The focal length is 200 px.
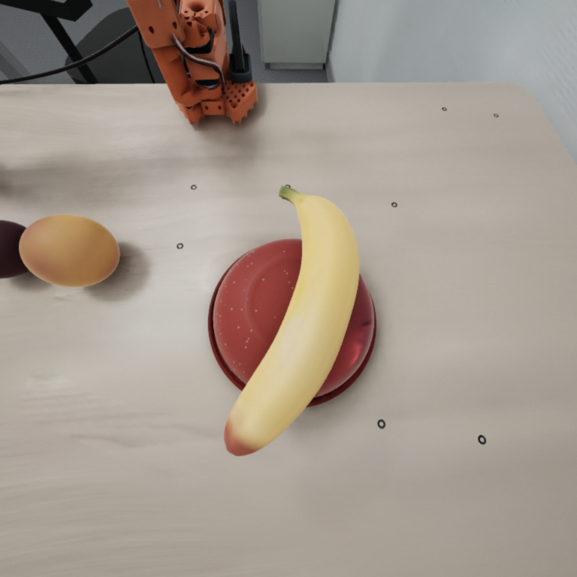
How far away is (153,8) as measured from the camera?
0.169 meters

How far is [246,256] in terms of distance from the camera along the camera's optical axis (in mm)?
175

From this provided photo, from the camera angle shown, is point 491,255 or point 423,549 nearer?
point 423,549

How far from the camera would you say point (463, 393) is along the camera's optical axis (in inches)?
7.43

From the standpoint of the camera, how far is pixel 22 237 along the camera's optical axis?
0.155 m

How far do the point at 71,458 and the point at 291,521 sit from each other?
18.2 centimetres

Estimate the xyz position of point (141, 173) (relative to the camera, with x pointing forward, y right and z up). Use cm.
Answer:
(24.7, -17.9, 14.1)

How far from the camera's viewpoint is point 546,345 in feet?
0.671

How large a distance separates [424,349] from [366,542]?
15.9 centimetres

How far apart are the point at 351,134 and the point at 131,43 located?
1033 millimetres

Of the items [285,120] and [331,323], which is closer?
[331,323]

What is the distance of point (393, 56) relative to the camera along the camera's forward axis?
0.714 metres

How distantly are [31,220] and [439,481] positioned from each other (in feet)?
1.555

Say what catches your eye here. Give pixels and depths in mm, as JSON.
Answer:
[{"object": "banana", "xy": [309, 309], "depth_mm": 110}, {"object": "yellow peach", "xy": [52, 243], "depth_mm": 155}]

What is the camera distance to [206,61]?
0.691 feet

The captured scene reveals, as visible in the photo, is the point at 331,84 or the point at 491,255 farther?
the point at 331,84

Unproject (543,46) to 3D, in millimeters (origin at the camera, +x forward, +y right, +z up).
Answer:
(329, 413, 392)

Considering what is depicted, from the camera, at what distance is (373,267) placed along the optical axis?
22.2 cm
